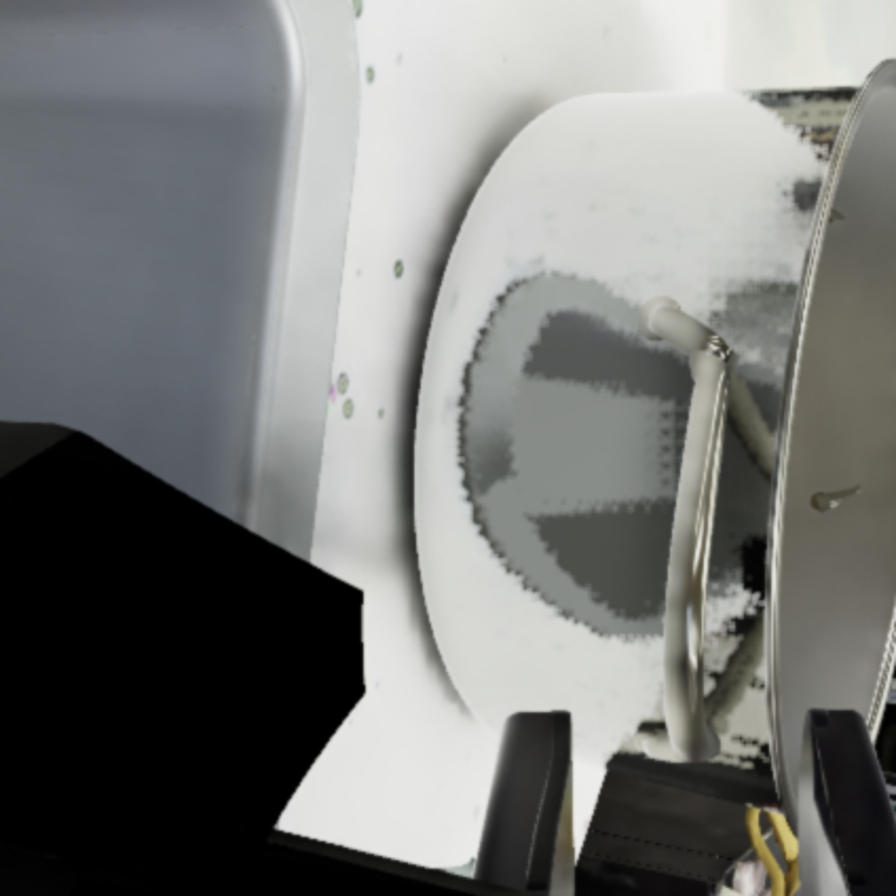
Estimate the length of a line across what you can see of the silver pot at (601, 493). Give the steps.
Physical size ≈ 10.7 cm
Edges: (638, 779), (706, 91)
Size in the image = √((706 - 638)² + (779 - 91)²) = 691 px
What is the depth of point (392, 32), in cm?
19.6
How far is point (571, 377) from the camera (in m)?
0.20
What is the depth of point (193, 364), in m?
0.17
